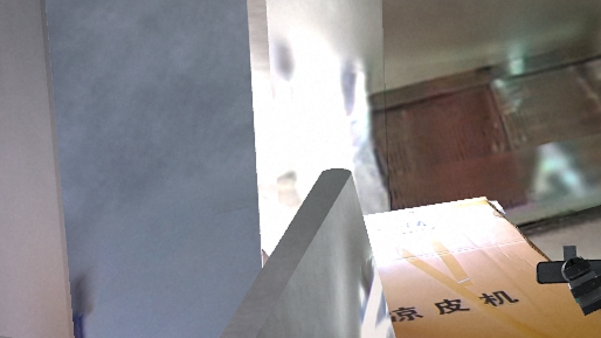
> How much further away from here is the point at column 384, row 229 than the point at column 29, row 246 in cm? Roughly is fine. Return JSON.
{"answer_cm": 83}
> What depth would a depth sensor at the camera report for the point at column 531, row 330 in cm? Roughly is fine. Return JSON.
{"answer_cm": 515}
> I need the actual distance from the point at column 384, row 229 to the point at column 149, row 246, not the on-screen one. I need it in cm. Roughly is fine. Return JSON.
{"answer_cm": 98}
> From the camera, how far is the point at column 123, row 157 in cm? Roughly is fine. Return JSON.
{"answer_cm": 477}
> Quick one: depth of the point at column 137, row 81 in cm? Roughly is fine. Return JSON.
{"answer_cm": 474}
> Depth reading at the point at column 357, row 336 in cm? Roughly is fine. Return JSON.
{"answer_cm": 430}
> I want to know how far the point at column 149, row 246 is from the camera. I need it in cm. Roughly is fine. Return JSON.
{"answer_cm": 486}
